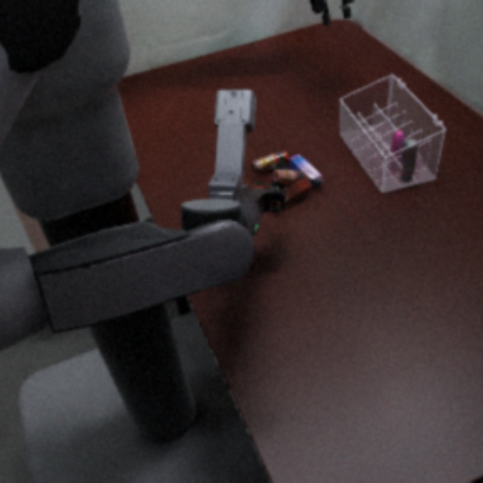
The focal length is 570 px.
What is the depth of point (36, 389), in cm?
126.6
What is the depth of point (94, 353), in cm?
132.2
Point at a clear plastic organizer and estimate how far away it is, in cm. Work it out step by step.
Location: (403, 111)
Endpoints: (359, 159), (427, 110)
Size in the image = sqrt((427 - 359)**2 + (159 - 110)**2) = 84 px
Real size ~ 12.8 cm
Distance = focal length * real size / size in the image = 570 * 12.8 / 84 = 86.9 cm
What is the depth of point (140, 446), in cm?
114.9
